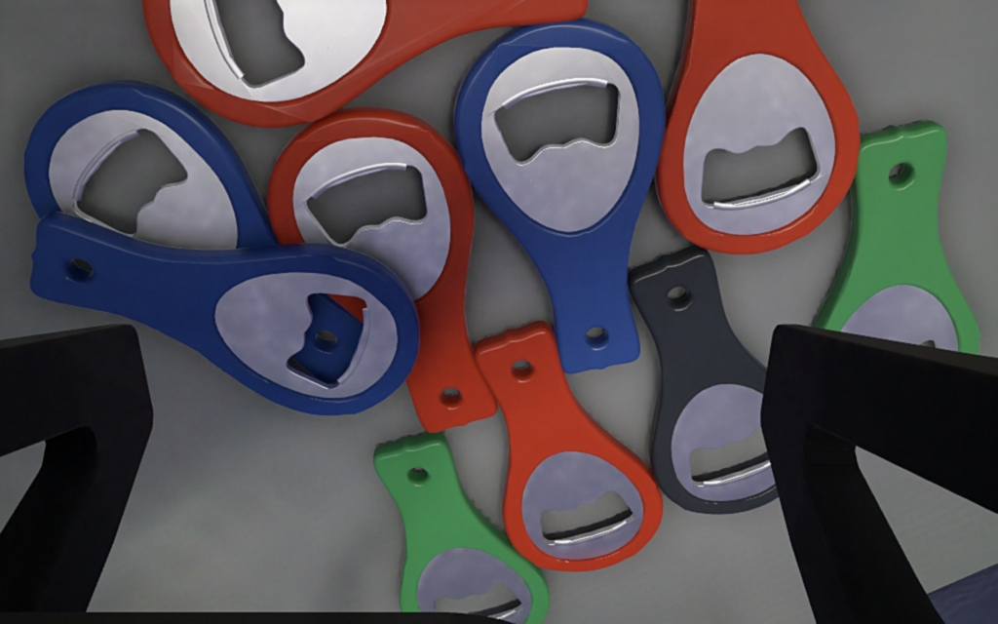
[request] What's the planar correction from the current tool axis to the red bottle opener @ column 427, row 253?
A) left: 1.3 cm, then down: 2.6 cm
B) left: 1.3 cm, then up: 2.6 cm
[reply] A
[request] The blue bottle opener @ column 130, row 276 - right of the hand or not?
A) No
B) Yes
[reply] A
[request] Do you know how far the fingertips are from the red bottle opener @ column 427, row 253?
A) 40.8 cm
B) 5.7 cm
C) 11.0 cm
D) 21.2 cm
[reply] C
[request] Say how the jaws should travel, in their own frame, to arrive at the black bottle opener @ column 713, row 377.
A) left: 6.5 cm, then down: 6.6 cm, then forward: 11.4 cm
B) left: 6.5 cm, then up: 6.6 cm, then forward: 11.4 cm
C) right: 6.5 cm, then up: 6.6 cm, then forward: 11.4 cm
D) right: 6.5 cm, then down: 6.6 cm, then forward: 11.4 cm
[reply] D
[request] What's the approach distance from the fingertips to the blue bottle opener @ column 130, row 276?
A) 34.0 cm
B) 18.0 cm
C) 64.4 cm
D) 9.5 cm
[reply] D
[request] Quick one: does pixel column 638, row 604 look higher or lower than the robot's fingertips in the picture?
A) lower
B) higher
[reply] A
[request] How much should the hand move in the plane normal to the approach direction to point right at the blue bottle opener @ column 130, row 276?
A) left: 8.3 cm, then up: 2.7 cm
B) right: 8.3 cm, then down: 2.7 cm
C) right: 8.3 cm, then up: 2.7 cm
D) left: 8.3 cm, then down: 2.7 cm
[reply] D
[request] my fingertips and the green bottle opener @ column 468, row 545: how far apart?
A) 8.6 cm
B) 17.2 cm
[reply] B
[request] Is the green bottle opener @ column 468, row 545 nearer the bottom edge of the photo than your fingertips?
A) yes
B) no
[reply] A
